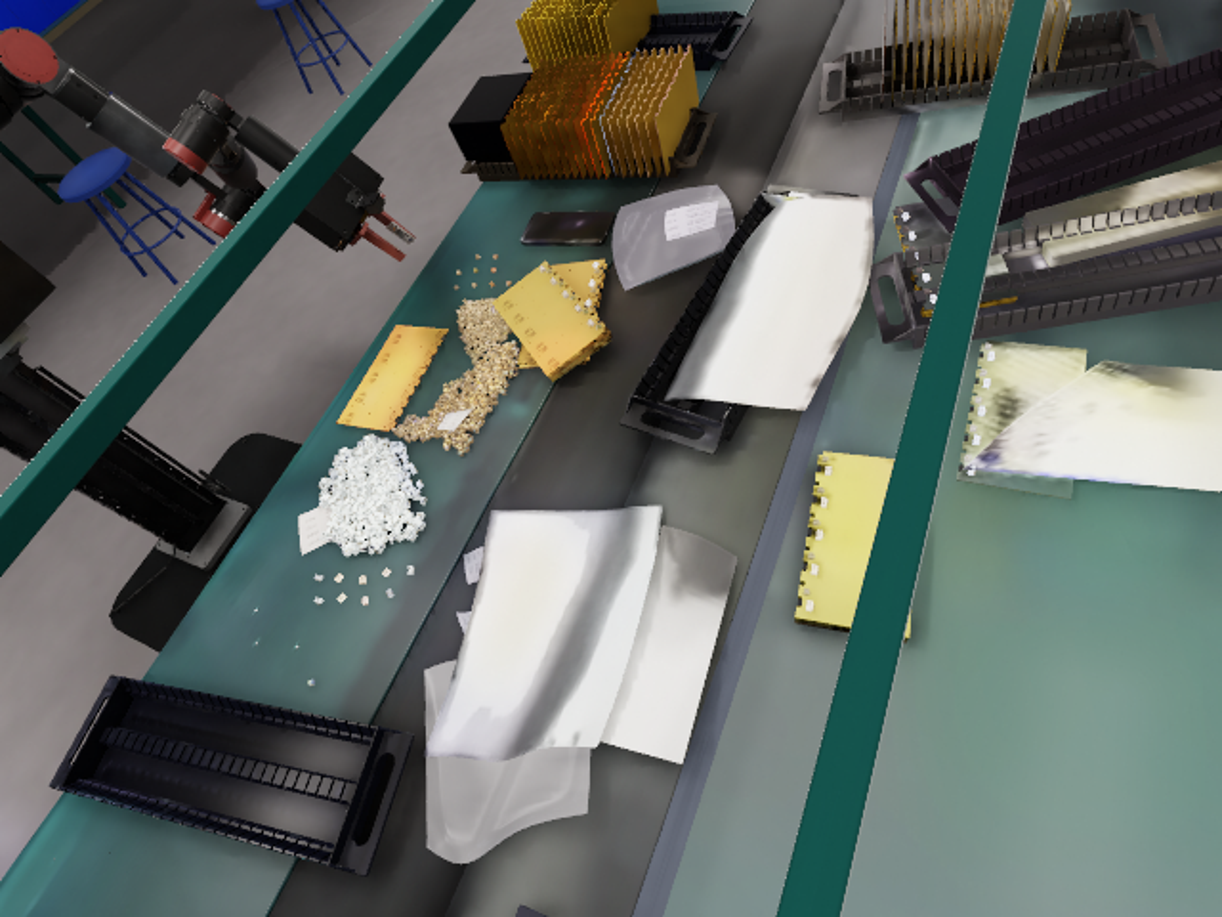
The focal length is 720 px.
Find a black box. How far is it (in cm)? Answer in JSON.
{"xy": [474, 123], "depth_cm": 129.4}
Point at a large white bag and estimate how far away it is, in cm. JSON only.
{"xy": [548, 663], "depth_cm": 80.2}
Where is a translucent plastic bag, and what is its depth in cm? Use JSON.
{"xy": [514, 801], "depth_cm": 73.0}
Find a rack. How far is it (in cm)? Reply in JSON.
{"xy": [718, 417], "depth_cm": 92.5}
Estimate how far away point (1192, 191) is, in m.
0.89
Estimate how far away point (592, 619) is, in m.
0.81
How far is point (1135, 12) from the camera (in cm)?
108.4
